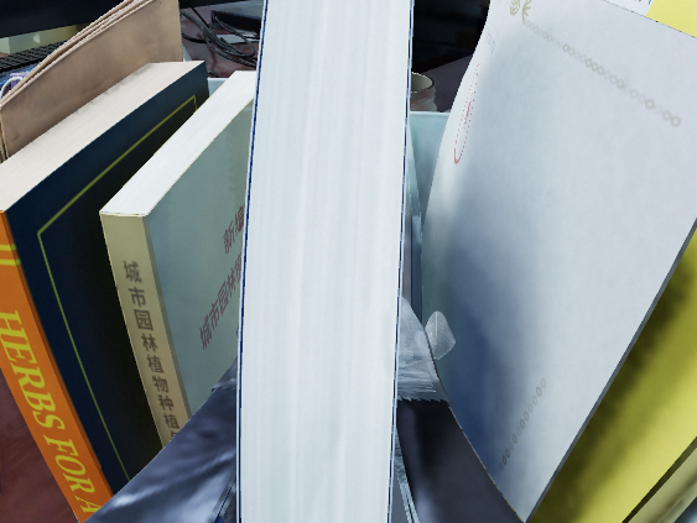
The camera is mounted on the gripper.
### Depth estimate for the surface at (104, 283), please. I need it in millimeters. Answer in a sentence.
The camera is separated from the surface at (104, 283) by 164 millimeters.

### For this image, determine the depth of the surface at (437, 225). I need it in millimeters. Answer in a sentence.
The distance between the lens and the surface at (437, 225) is 256 millimeters.

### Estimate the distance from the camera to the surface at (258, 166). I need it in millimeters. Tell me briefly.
The surface at (258, 166) sits 66 millimeters from the camera.

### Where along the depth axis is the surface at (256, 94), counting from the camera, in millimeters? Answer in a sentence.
The distance between the lens and the surface at (256, 94) is 66 millimeters.

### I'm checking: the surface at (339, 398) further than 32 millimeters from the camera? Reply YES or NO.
YES

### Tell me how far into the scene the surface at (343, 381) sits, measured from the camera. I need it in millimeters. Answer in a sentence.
From where the picture was taken, the surface at (343, 381) is about 66 millimeters away.

